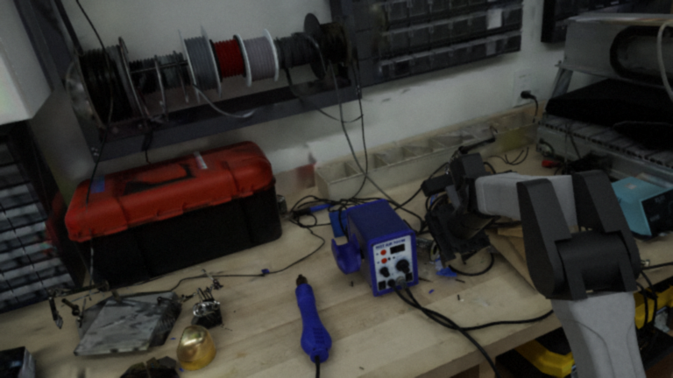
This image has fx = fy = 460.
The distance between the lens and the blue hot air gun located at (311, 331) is 81.9 centimeters.
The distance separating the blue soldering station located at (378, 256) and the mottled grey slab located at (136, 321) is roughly 49.6 centimeters.
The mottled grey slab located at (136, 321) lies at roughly 90.8 centimeters from the camera.
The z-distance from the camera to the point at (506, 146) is 146.5 centimeters.
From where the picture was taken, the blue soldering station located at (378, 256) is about 89.5 centimeters away.
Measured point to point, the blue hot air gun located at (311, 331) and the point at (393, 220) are 27.2 centimeters apart.
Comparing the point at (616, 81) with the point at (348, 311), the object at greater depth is the point at (616, 81).
